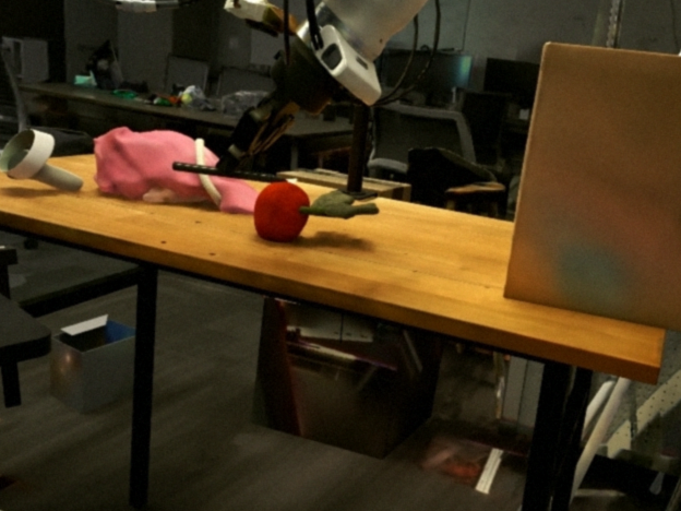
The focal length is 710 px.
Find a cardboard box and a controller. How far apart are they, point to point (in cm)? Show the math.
Cardboard box: pixel (600, 158), depth: about 81.9 cm
Controller: pixel (36, 164), depth: about 107.5 cm
Gap across the image: about 79.7 cm
Depth gap = 107.5 - 81.9 = 25.6 cm
Straight-line distance = sqrt(gap across the image^2 + depth gap^2) = sqrt(79.7^2 + 25.6^2) = 83.7 cm
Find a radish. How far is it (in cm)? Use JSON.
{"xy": [284, 212], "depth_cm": 98.8}
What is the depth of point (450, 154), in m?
2.314
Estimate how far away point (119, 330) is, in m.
2.384
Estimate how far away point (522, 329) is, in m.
0.792
